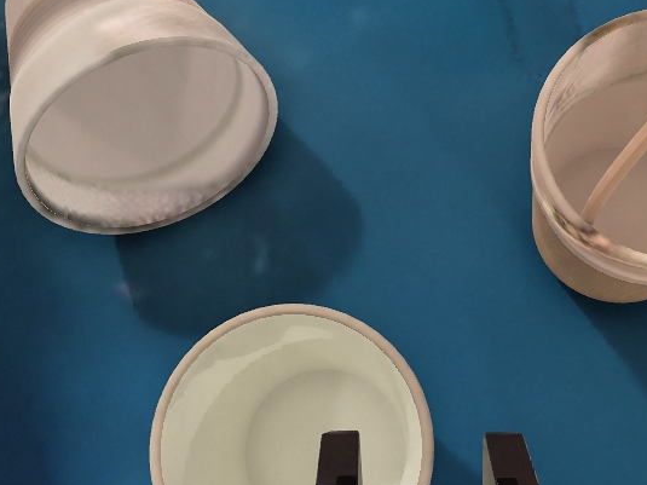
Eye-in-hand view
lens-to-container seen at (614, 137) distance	0.248 meters.
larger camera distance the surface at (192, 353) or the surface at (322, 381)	The surface at (322, 381).
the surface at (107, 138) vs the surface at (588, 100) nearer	The surface at (588, 100).
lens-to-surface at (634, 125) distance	0.240 meters.
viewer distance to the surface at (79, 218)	0.254 meters.
